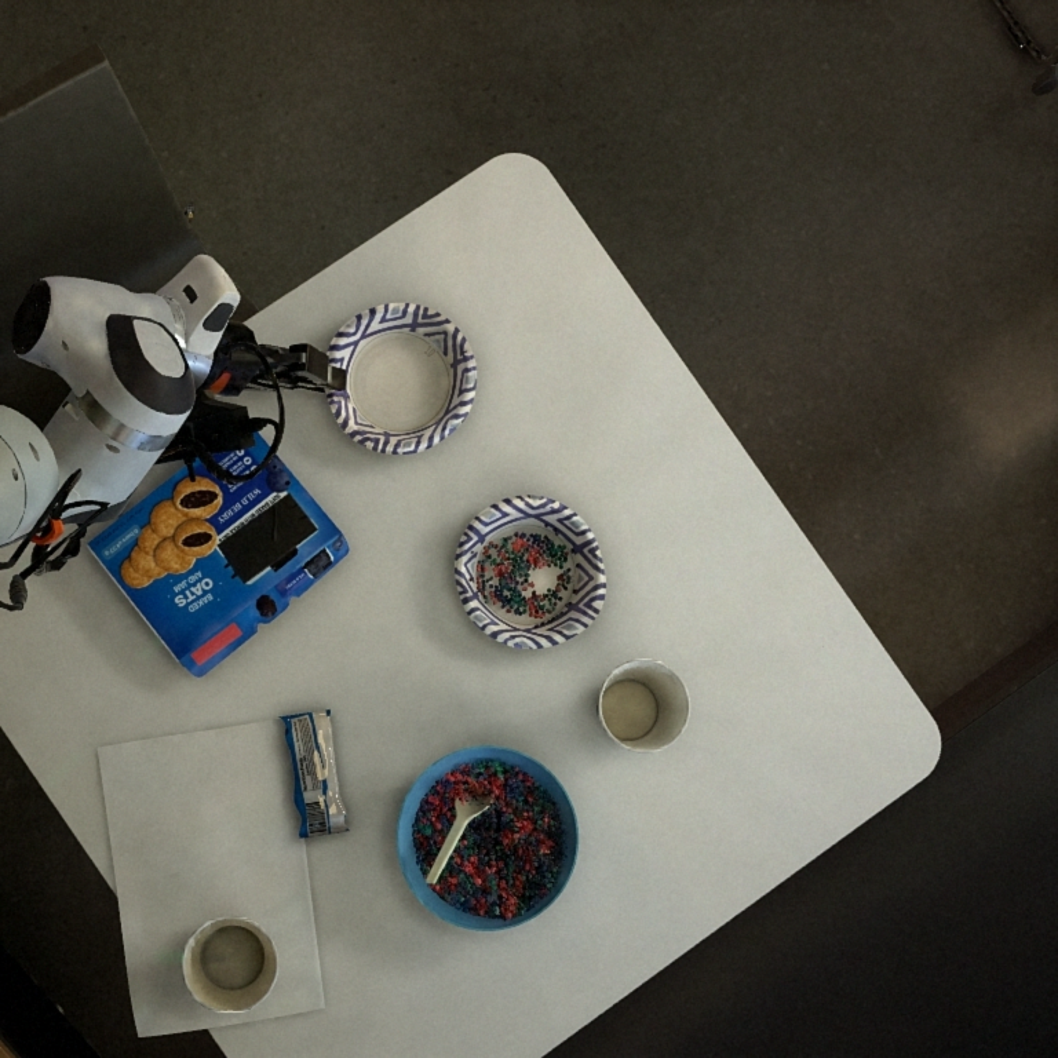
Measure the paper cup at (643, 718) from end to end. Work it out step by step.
Actual size ≈ 9.0 cm
Edge pixels: (643, 658), (643, 753)
Apparent size = 753 − 658 = 95 px
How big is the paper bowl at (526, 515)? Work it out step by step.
Actual size ≈ 15.2 cm
Edge pixels: (505, 498), (554, 645)
Apparent size = √((554 − 505)² + (645 − 498)²) = 155 px
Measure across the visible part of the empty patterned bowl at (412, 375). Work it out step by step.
Actual size ≈ 15.1 cm
Edge pixels: (400, 303), (400, 454)
Apparent size = 454 − 303 = 151 px
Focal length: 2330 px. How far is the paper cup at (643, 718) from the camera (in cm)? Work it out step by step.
Depth = focal length × actual size ÷ apparent size = 2330 × 9.0 ÷ 95 = 220.7 cm
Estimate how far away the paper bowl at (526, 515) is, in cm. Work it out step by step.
Depth = focal length × actual size ÷ apparent size = 2330 × 15.2 ÷ 155 = 228.5 cm
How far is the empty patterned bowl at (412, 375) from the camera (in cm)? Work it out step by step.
Depth = focal length × actual size ÷ apparent size = 2330 × 15.1 ÷ 151 = 233.0 cm
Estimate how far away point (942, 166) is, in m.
3.216
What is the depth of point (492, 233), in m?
2.361
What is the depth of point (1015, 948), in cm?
258.2
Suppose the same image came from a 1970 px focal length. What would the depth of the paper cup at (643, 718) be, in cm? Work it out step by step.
Depth = focal length × actual size ÷ apparent size = 1970 × 9.0 ÷ 95 = 186.6 cm
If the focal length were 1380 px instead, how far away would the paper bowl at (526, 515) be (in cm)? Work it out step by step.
Depth = focal length × actual size ÷ apparent size = 1380 × 15.2 ÷ 155 = 135.3 cm
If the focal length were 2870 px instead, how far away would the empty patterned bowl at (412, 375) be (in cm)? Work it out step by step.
Depth = focal length × actual size ÷ apparent size = 2870 × 15.1 ÷ 151 = 287.0 cm
